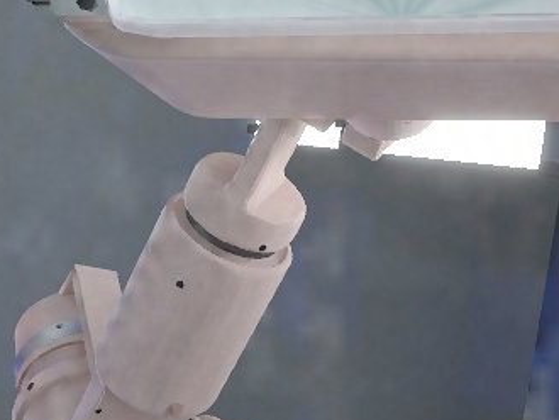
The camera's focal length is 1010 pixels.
How far is the spot at 177,266 from the spot at 185,109?
A. 18 cm B. 34 cm
A. 18 cm

Between the spot at 105,303 and the spot at 514,99, how far is it?
A. 80 cm B. 41 cm
B. 41 cm

I'd like the distance from the camera to the spot at 266,156.
A. 91 cm B. 10 cm C. 44 cm D. 21 cm
C. 44 cm

Guess how far the spot at 185,109 is from the lens.
A. 14 cm B. 7 cm C. 60 cm D. 29 cm
D. 29 cm

The spot at 285,200 from the spot at 522,4, distance?
A. 122 cm B. 37 cm C. 20 cm D. 67 cm
B. 37 cm

The spot at 177,266 — depth?
A. 47 cm B. 22 cm
A. 47 cm

Depth estimate for the spot at 522,4, please.
A. 68 cm B. 11 cm C. 37 cm D. 20 cm
B. 11 cm

